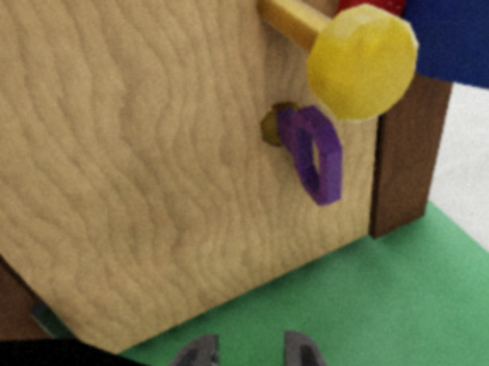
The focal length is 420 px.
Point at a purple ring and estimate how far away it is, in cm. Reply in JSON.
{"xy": [324, 189], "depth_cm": 14.0}
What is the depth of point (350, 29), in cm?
8.6
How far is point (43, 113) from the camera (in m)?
0.12
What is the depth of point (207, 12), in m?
0.12
